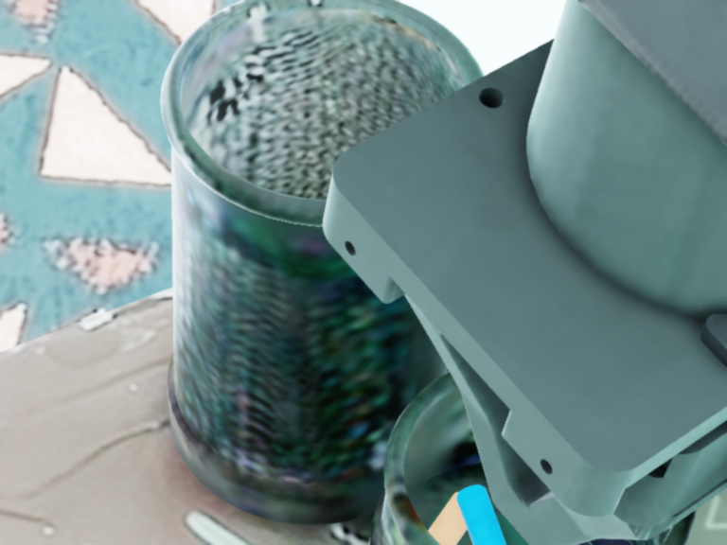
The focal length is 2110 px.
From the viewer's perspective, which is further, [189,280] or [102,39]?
[102,39]

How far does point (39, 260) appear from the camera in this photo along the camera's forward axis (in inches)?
74.93

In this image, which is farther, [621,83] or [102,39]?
[102,39]

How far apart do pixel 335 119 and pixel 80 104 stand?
161.3 centimetres

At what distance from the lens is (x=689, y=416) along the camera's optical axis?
294 mm

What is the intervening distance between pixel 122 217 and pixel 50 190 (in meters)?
0.075

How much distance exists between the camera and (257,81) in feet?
1.450

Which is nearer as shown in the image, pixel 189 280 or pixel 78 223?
pixel 189 280

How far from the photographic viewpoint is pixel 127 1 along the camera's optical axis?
2.138 meters

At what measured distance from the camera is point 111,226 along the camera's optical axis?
1936 millimetres

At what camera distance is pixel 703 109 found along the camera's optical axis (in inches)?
10.04

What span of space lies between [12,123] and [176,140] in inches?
65.00

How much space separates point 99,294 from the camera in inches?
74.02

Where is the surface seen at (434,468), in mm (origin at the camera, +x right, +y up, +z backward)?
(16, -43, -466)

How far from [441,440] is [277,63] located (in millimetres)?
89

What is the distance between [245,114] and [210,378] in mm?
56

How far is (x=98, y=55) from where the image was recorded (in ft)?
6.844

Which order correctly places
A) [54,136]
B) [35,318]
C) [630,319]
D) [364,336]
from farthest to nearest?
[54,136] → [35,318] → [364,336] → [630,319]

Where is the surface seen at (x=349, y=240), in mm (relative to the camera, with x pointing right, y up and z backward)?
(-2, 5, -313)

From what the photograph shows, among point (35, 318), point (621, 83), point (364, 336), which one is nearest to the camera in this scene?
point (621, 83)

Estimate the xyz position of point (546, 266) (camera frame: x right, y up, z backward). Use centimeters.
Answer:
(2.7, 0.1, -30.6)

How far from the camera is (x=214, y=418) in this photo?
0.449 meters
